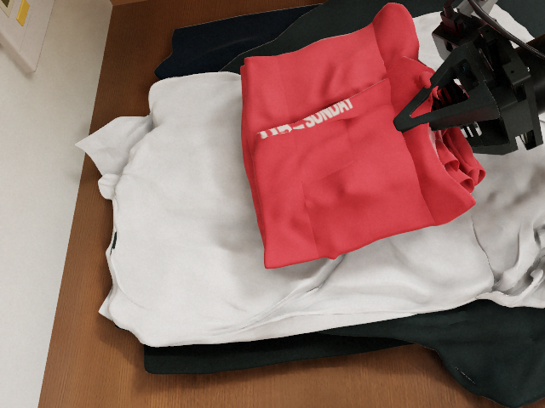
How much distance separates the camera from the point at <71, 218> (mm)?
614 millimetres
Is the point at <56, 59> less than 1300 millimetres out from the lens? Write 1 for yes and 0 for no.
1
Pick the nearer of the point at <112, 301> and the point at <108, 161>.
The point at <112, 301>
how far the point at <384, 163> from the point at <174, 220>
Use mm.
234 millimetres
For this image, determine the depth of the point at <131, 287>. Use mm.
522 millimetres
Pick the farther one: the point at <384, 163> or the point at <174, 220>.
The point at <174, 220>
